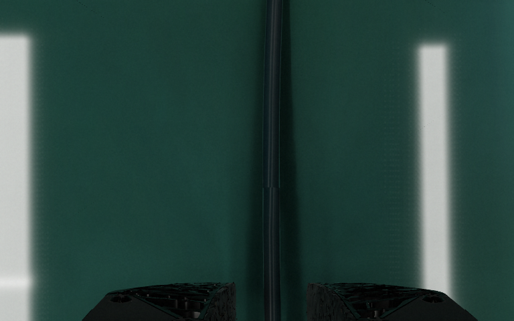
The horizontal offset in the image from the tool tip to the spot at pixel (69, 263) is 6.7 cm left.
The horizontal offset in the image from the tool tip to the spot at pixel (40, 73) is 7.7 cm left.
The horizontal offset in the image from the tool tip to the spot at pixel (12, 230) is 8.6 cm left.
